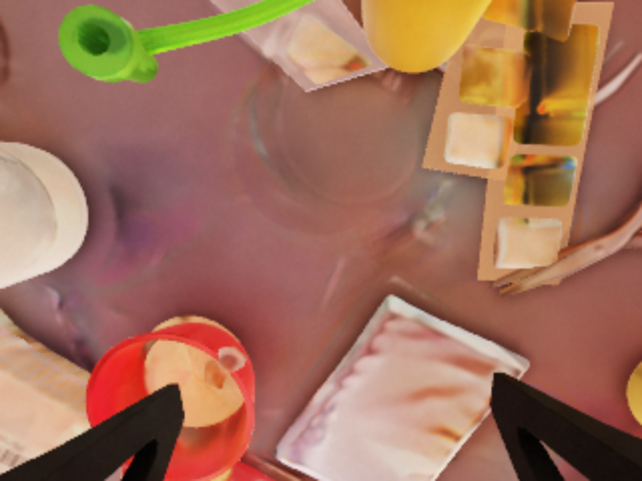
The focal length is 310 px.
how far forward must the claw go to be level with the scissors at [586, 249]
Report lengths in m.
0.099 metres
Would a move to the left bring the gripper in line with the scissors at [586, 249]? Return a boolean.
False
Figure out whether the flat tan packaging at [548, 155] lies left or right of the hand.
Right
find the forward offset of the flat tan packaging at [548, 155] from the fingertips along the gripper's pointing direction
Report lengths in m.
0.109 metres
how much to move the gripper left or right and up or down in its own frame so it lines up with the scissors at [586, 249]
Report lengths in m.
0.158 metres to the right, then 0.014 metres up
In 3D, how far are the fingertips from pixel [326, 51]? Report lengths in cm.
18.2 centimetres
